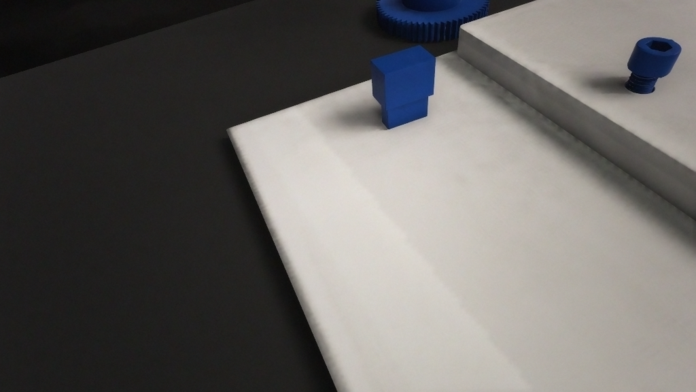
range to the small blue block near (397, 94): 14.9 cm.
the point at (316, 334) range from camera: 10.6 cm.
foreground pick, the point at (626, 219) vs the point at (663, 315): The point at (663, 315).
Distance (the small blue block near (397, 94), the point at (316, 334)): 8.9 cm.
